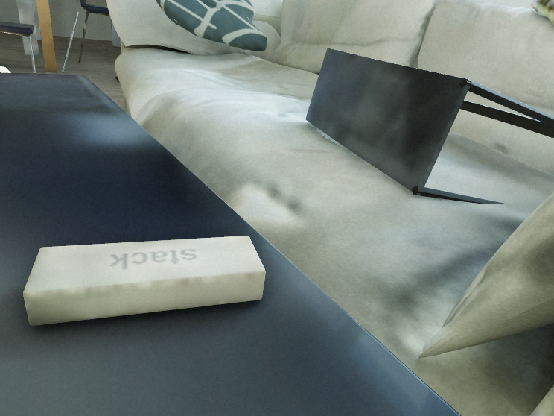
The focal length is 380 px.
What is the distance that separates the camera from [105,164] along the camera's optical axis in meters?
0.244

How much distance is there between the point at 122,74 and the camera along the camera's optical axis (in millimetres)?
1270

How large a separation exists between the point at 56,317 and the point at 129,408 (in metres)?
0.041

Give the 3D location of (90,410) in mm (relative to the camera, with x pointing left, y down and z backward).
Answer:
(49, 53, -99)

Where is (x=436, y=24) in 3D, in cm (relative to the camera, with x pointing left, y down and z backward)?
(-40.1, -45.9, -95.3)

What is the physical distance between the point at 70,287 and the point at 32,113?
0.268m

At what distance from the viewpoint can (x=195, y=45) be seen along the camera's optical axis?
5.323 ft

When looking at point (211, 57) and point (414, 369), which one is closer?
point (414, 369)

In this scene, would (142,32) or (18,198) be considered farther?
(142,32)

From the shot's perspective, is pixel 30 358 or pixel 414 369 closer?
pixel 30 358

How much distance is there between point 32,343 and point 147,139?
0.680ft

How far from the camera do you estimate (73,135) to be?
285 mm

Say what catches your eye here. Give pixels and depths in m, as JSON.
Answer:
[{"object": "small cream block", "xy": [89, 283], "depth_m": 0.121}]

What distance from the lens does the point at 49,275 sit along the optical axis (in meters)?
0.122

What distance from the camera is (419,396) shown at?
0.115 metres

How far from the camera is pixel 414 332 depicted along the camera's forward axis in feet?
0.723

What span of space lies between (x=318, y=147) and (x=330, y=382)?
1.253 feet

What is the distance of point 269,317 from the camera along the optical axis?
0.138 m
